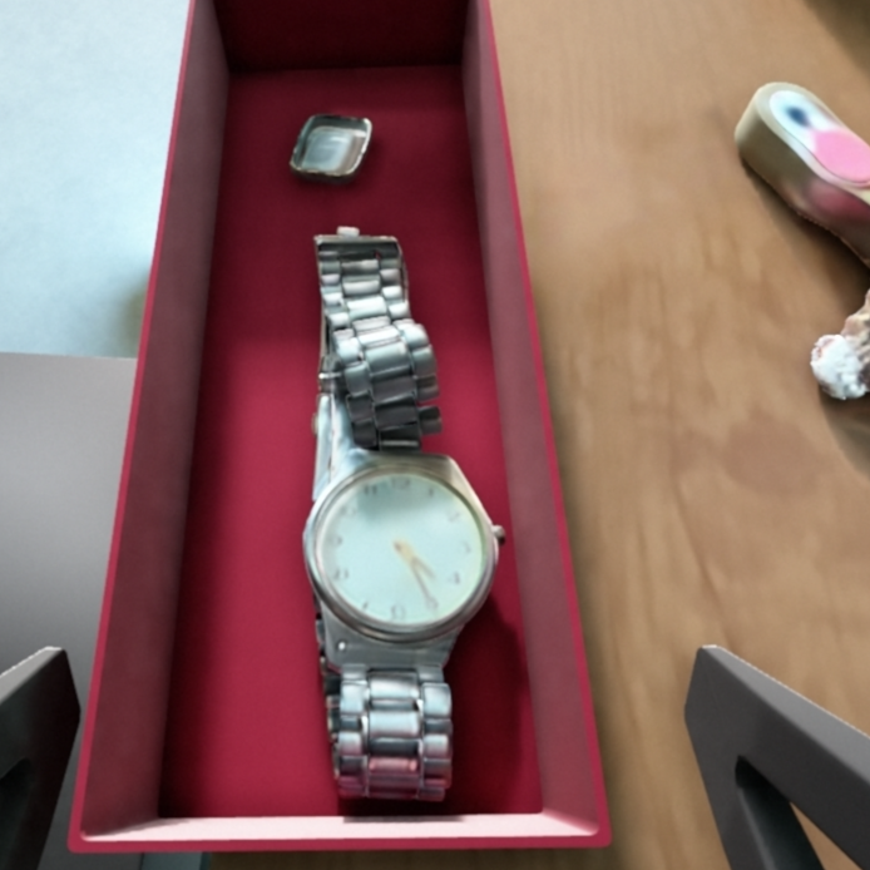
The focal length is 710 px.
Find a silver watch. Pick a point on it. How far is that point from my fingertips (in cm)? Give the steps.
Where the fingertips would meet: at (378, 679), depth ≈ 10.6 cm
Silver watch: at (395, 604), depth ≈ 11.6 cm
Forward = object depth − fingertip depth = 11.6 − 10.6 = 1.0 cm
Right of the fingertips ≈ 0.3 cm
Down from the fingertips ≈ -0.8 cm
Distance = √(forward² + right² + down²) = √(1.0² + 0.3² + (-0.8)²) = 1.3 cm
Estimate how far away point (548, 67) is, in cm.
19.0
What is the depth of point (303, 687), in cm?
12.1
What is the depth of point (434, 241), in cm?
16.2
